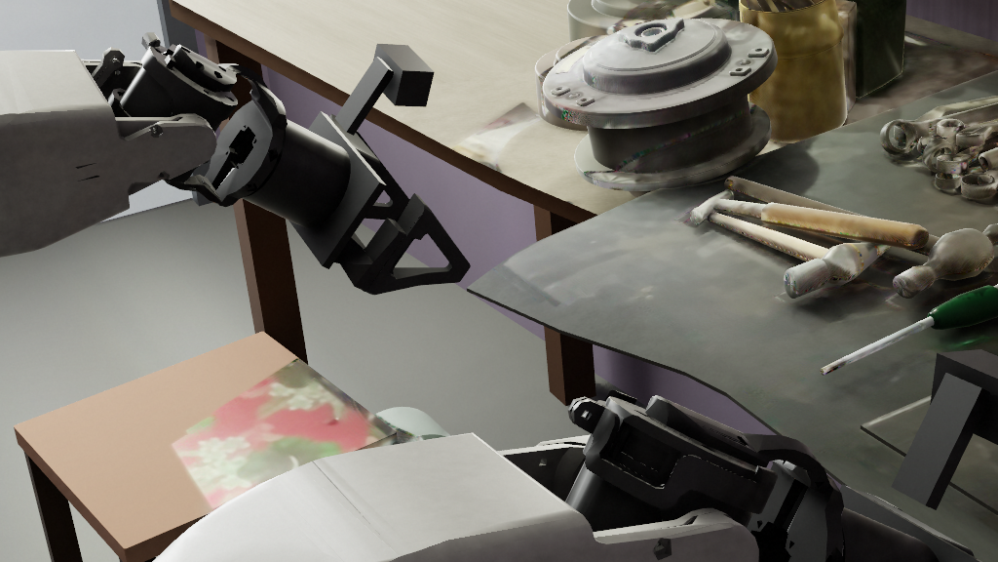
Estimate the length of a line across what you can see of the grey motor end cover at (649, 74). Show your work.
True size ≈ 20.7 cm
Endpoints: (543, 101), (773, 43)
Size in the image = sqrt((773 - 543)^2 + (101 - 43)^2) = 237 px
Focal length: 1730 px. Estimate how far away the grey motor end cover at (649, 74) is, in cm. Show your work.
Distance from the camera = focal length * true size / size in the image = 1730 * 20.7 / 237 = 151.1 cm
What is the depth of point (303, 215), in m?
1.092
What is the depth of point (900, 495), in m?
1.058
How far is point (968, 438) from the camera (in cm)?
64.0
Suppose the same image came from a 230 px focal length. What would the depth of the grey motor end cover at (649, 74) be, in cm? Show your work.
Distance from the camera = focal length * true size / size in the image = 230 * 20.7 / 237 = 20.1 cm
